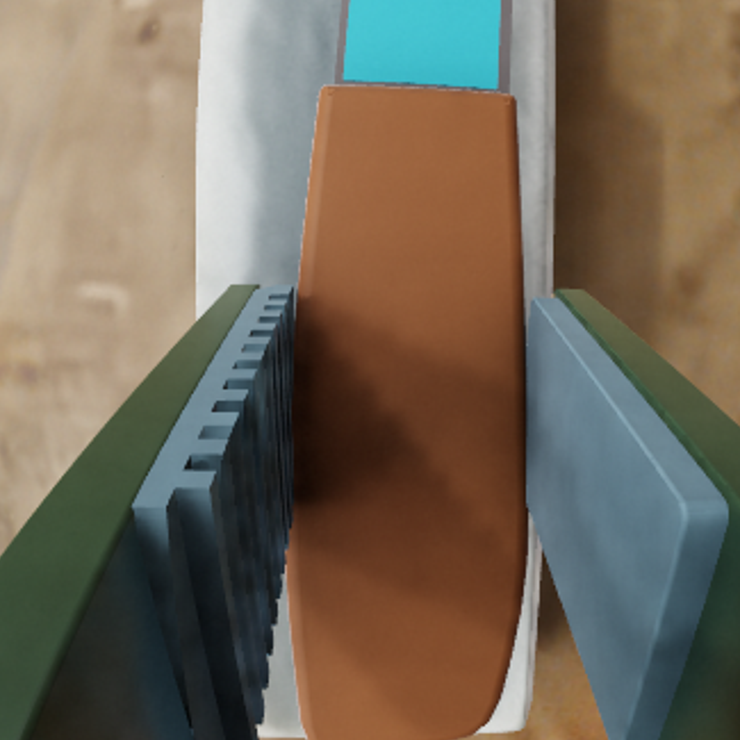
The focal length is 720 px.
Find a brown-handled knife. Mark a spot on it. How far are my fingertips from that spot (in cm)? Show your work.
Where the fingertips would meet: pixel (406, 386), depth ≈ 8.3 cm
Brown-handled knife: pixel (381, 310), depth ≈ 7.7 cm
Ahead = object depth − fingertip depth = 7.7 − 8.3 = -0.6 cm
Right of the fingertips ≈ -0.2 cm
Down from the fingertips ≈ -0.8 cm
Distance = √(ahead² + right² + down²) = √((-0.6)² + (-0.2)² + (-0.8)²) = 1.0 cm
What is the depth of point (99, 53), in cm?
12.9
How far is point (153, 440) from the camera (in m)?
0.042
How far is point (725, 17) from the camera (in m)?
0.140
